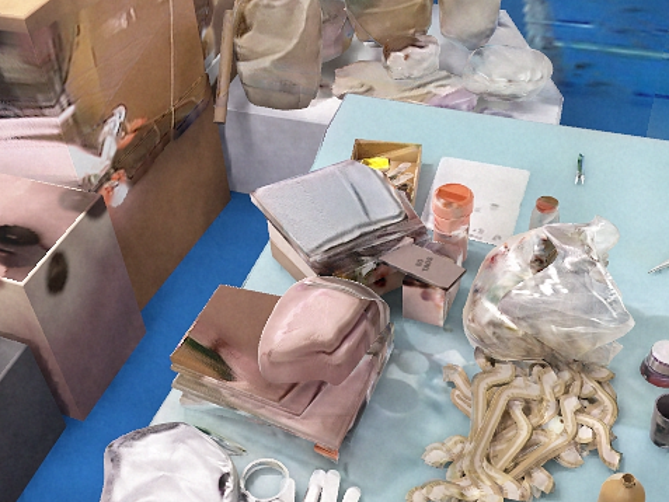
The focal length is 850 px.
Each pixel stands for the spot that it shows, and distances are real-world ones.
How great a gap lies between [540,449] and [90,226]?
4.735 feet

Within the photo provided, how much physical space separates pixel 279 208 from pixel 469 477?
2.334ft

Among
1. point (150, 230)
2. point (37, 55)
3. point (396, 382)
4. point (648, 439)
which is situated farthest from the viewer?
point (150, 230)

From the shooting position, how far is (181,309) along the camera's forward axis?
295.3cm

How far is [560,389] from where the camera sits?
1683 millimetres

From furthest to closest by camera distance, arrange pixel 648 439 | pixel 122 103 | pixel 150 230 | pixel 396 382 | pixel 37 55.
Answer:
pixel 150 230 → pixel 122 103 → pixel 37 55 → pixel 396 382 → pixel 648 439

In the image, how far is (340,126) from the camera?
2.417 metres

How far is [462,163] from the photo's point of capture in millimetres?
2260

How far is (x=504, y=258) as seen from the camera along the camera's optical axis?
1.750 m

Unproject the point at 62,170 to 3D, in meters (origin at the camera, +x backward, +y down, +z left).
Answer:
(-2.457, -0.239, 0.803)

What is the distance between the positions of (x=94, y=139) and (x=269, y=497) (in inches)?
53.08

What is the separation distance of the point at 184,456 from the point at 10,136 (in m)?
1.304

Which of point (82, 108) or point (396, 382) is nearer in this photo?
point (396, 382)

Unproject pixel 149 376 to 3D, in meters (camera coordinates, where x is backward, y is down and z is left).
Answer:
(-2.739, 0.413, 0.609)

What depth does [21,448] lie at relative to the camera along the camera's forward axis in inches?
94.01

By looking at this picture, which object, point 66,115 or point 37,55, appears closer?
point 37,55

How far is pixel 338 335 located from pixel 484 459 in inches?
13.75

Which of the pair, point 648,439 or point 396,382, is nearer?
point 648,439

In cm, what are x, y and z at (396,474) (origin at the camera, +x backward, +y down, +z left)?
(-159.5, 42.1, -11.6)

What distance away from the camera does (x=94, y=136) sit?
2.482 metres

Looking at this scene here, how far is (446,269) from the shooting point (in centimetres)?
179.3

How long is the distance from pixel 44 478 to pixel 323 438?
1.290 m

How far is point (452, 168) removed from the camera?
2.245 m
